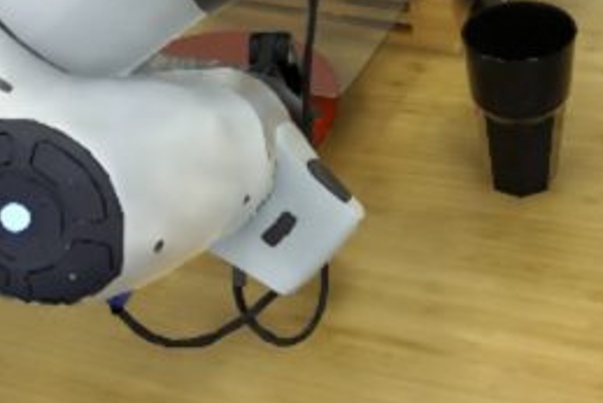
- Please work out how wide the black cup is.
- 64 millimetres
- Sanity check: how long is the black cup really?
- Best guess, 142 millimetres.
